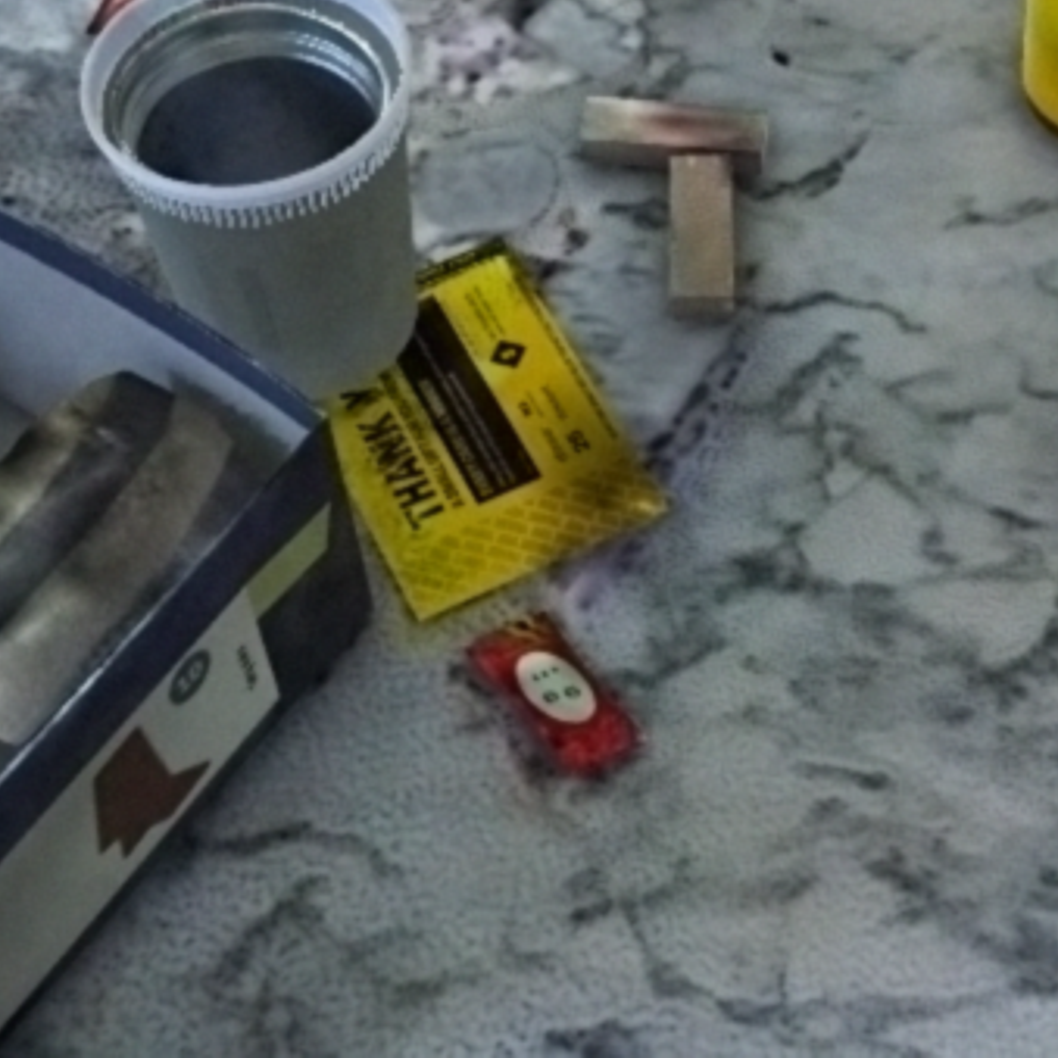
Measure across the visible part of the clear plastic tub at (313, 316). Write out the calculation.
Actual size ≈ 10.1 cm
Edge pixels: (122, 183), (408, 176)
Size in the image = √((408 - 122)² + (183 - 176)²) = 286 px
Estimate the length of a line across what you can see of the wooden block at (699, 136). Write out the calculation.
Actual size ≈ 7.7 cm
Edge pixels: (581, 128), (767, 141)
Size in the image = √((767 - 581)² + (141 - 128)²) = 186 px
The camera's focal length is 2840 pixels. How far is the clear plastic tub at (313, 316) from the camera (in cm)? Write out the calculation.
Distance = focal length · actual size / size in the image = 2840 · 10.1 / 286 = 100.3 cm
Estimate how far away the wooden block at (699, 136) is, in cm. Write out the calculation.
Distance = focal length · actual size / size in the image = 2840 · 7.7 / 186 = 117.6 cm
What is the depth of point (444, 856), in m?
0.98
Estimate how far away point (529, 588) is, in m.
1.05
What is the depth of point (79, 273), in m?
1.00
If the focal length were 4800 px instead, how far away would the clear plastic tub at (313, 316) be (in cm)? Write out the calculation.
Distance = focal length · actual size / size in the image = 4800 · 10.1 / 286 = 169.5 cm
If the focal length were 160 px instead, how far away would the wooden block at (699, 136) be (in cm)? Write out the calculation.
Distance = focal length · actual size / size in the image = 160 · 7.7 / 186 = 6.6 cm
